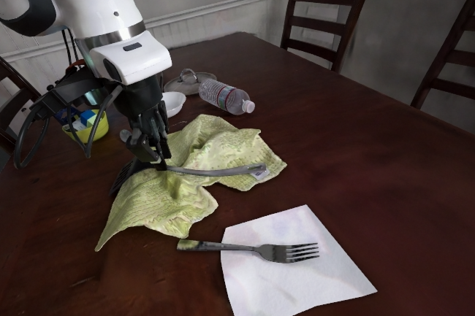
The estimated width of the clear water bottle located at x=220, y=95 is 6.2 cm.
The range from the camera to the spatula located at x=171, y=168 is 45.4 cm.
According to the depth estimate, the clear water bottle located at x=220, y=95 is 61.0 cm from the camera.
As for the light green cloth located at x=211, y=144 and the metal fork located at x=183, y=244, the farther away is the light green cloth.
